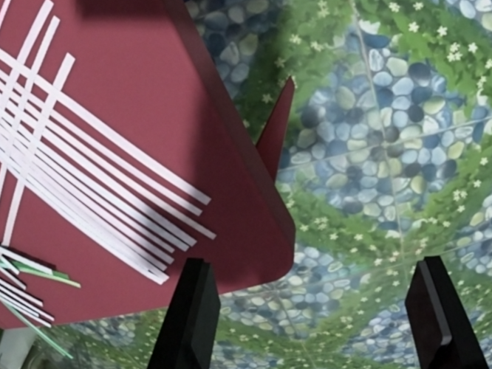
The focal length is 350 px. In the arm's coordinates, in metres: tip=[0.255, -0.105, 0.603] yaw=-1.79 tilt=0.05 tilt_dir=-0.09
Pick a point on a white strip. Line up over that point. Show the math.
White strip: pixel (37, 266)
Where the gripper would land: (303, 44)
Error right in the image: about -0.329 m
Error up in the image: about -0.165 m
Image right, in the arm's axes = (cos(yaw), sin(yaw)) = (cos(-1.79), sin(-1.79)) = (-0.217, -0.976)
Image up, in the arm's axes = (-sin(yaw), cos(yaw)) = (0.976, -0.217)
Move = error right * image right + error up * image up = -0.329 * (-0.217, -0.976) + (-0.165) * (0.976, -0.217) = (-0.090, 0.357) m
Target = tip + move = (0.255, -0.105) + (-0.090, 0.357) = (0.165, 0.252) m
Length of the move = sqrt((-0.090)^2 + 0.357^2) = 0.368 m
Lined up already (within 0.02 m)? 0.368 >= 0.02, so no
